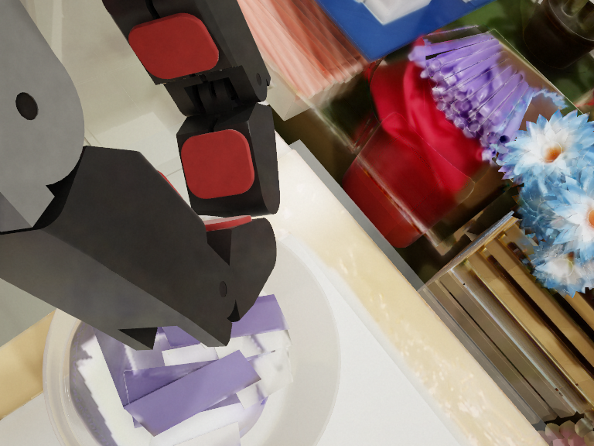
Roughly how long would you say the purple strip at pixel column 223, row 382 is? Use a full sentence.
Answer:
From one end to the other, the purple strip at pixel column 223, row 382 is roughly 6.0 cm.
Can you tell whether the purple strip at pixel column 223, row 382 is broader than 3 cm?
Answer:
Nope.
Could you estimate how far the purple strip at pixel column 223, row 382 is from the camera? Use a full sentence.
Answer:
The purple strip at pixel column 223, row 382 lies at roughly 26.2 cm from the camera.
